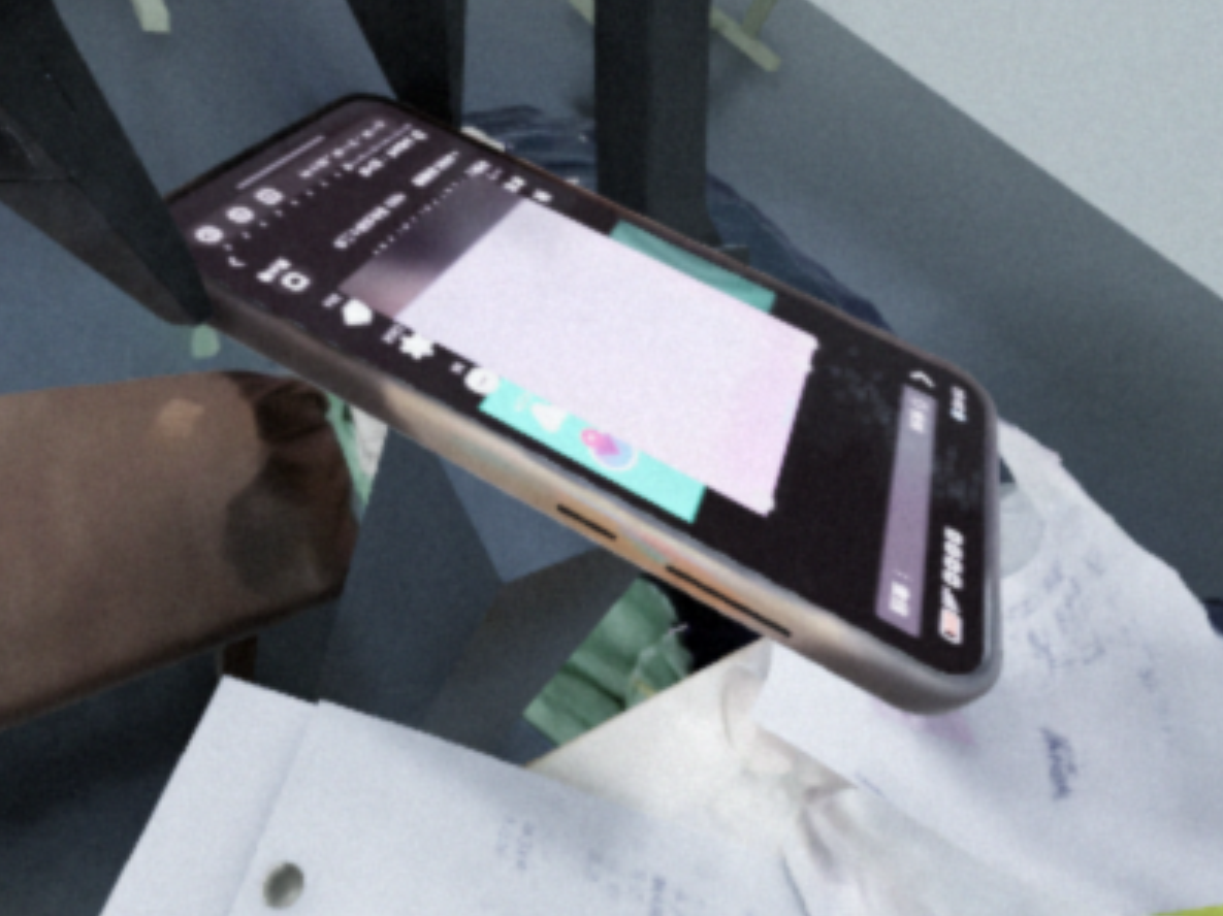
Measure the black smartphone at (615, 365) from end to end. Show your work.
Physical span ≈ 16.9 cm
Edge pixels: (237, 155), (999, 578)
Apparent span = √((999 - 237)² + (578 - 155)²) = 872 px
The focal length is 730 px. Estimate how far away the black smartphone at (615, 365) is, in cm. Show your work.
Depth = focal length × physical span / apparent span = 730 × 16.9 / 872 = 14.1 cm
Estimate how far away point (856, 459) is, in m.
0.138
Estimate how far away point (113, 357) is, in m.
1.262
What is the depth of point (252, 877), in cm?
25.2
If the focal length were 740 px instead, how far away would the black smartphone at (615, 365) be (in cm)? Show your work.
Depth = focal length × physical span / apparent span = 740 × 16.9 / 872 = 14.3 cm
